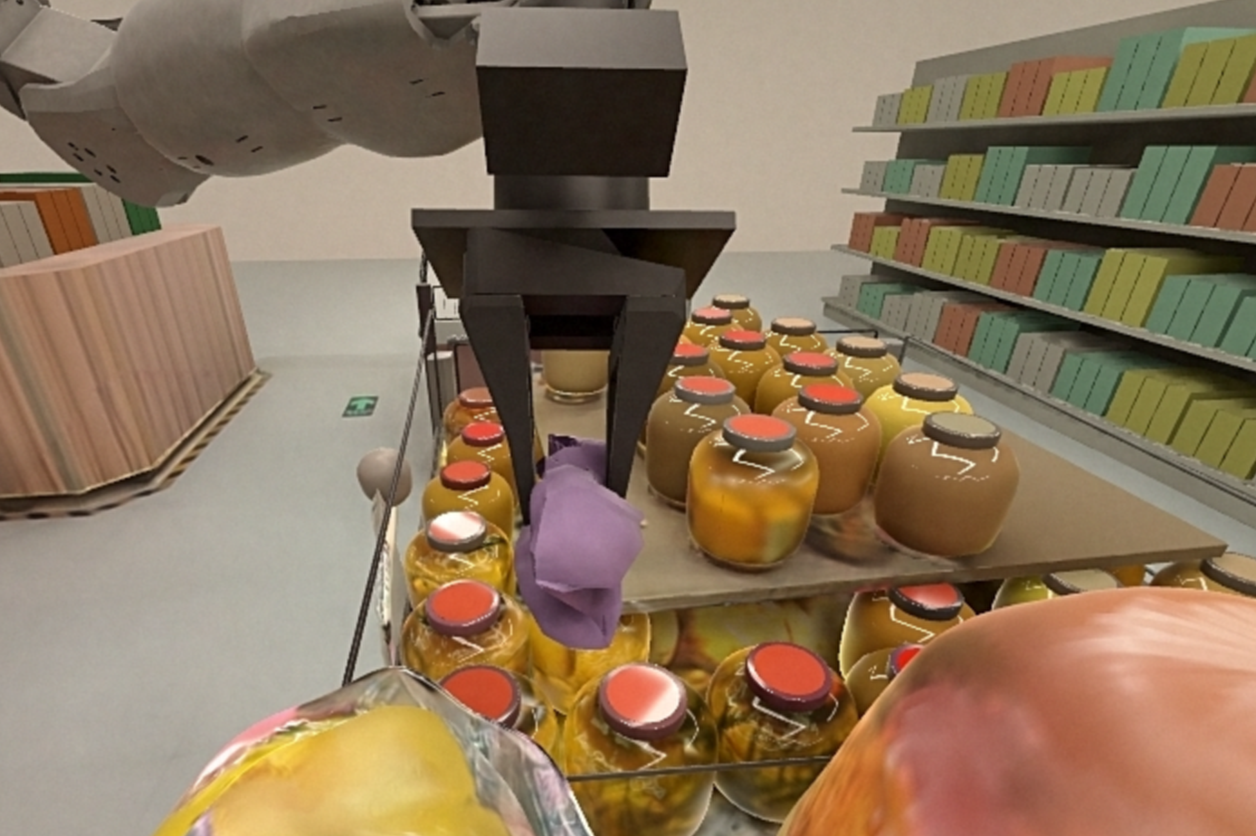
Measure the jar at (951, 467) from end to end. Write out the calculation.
True size ≈ 14.9 cm
Endpoints: (923, 553), (969, 414)
Size in pixels = √((969 - 923)² + (553 - 414)²) = 146 px
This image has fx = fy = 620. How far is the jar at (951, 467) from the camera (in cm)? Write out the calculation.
Distance from the camera = focal length × true size / size in pixels = 620 × 14.9 / 146 = 63.3 cm
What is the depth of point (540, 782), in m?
0.231
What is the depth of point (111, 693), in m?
1.559
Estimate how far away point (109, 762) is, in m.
1.385
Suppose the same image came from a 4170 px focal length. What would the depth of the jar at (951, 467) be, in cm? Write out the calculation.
Distance from the camera = focal length × true size / size in pixels = 4170 × 14.9 / 146 = 425.6 cm
